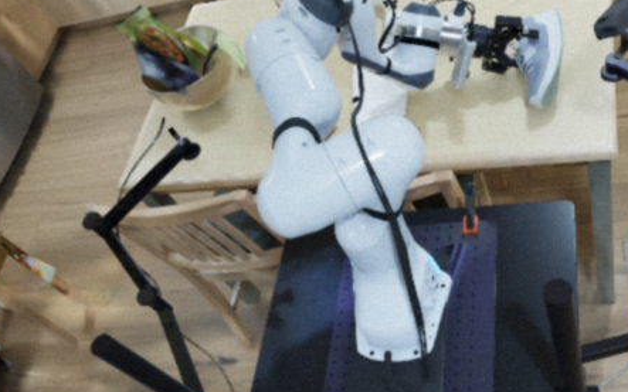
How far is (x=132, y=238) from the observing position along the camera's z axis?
6.138 ft

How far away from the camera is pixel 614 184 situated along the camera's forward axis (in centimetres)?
218.2

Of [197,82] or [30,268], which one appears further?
[30,268]

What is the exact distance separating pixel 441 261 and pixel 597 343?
390mm

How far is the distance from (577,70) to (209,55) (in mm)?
921

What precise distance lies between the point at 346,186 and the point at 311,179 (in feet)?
0.163

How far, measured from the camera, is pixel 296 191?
926mm

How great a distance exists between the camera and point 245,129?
1.847m

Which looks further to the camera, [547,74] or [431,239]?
[547,74]

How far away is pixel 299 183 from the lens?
3.042 ft

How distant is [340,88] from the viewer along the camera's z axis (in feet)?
5.907

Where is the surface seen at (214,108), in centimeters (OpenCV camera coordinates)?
(-27.8, -24.6, 195.0)

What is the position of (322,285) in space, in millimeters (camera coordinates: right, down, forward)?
(18, 180, 1339)

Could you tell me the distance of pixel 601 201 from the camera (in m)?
1.552

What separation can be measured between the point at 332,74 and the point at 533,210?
78.3 centimetres

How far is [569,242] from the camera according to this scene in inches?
46.69

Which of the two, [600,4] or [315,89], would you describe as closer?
[315,89]
